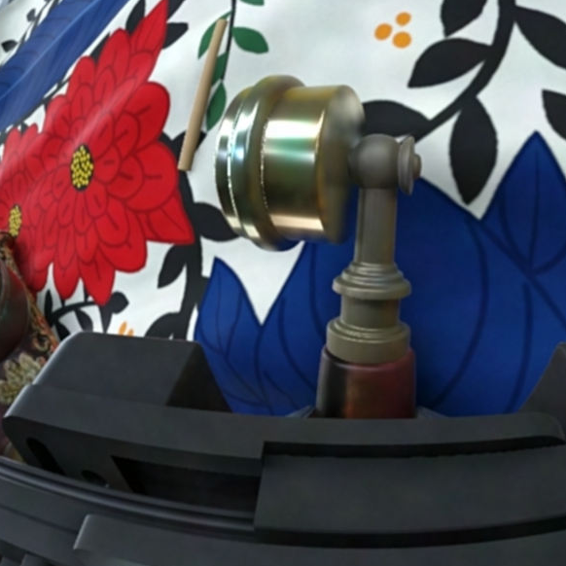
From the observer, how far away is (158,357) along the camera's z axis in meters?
0.051

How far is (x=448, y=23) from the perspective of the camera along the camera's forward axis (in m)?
0.165

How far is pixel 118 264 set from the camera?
0.280m

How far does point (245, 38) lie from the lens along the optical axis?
0.220 metres

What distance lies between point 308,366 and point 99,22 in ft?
1.019

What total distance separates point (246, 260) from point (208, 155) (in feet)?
0.201

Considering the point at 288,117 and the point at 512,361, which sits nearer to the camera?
the point at 288,117

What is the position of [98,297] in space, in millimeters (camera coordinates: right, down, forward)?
(-126, 12, 294)

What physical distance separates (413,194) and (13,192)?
0.367m

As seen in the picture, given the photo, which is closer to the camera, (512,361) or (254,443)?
(254,443)

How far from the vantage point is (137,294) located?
270 mm

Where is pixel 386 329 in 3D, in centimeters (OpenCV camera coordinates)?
(3.2, 1.5, 13.7)

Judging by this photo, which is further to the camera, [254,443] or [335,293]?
[335,293]

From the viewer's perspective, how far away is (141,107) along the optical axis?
260mm

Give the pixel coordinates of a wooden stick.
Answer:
[192, 148]

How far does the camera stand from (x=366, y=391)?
5.30 inches

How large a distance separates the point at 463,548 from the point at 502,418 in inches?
0.55

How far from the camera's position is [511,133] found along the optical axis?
0.152 m
